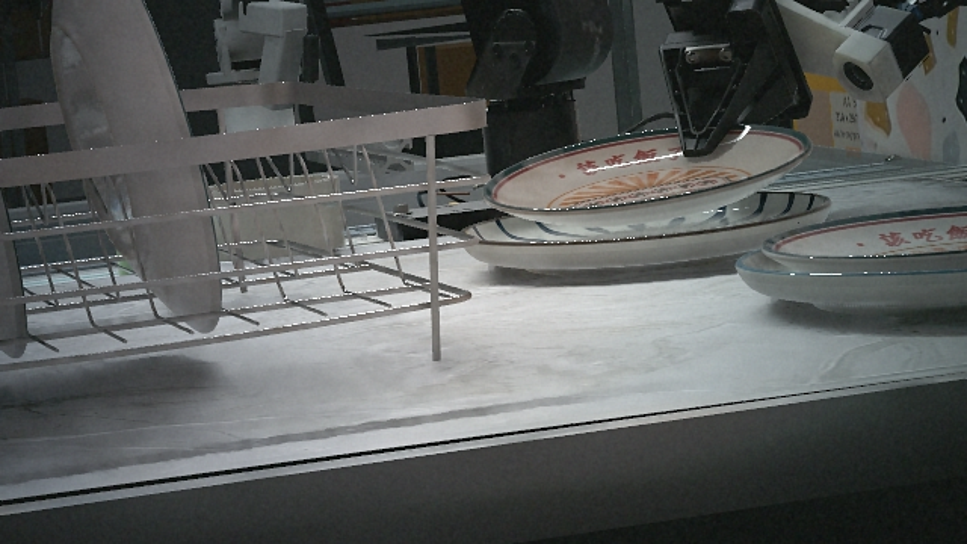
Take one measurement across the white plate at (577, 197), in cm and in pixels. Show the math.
True size ≈ 17.7 cm
Opposite edges: (485, 201), (811, 151)
Apparent size = √((811 − 485)² + (201 − 151)²) = 330 px
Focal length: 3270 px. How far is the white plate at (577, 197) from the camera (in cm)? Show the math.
Distance from the camera = focal length × true size / apparent size = 3270 × 17.7 / 330 = 175.4 cm
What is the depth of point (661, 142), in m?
1.856
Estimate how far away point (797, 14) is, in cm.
186.3
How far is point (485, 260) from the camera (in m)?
1.745
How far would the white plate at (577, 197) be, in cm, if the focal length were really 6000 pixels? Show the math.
Distance from the camera = focal length × true size / apparent size = 6000 × 17.7 / 330 = 321.8 cm
